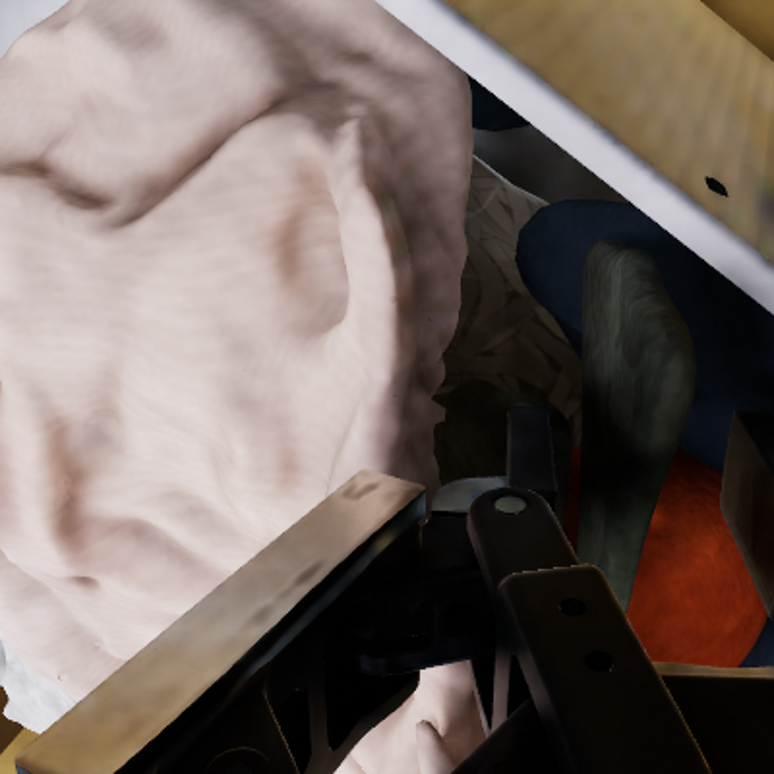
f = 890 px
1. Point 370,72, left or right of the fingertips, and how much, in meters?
Should be 0.050 m left.
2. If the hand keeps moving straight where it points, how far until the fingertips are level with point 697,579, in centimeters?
About 1.5 cm along the axis.
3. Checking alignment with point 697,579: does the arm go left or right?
I'm going with right.
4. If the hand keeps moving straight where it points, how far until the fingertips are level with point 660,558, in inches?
Around 0.6 in forward.
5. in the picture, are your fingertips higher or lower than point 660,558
The fingertips are higher in the picture.
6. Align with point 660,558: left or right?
right
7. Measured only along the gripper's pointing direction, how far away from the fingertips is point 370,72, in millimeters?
Close to 21 mm.
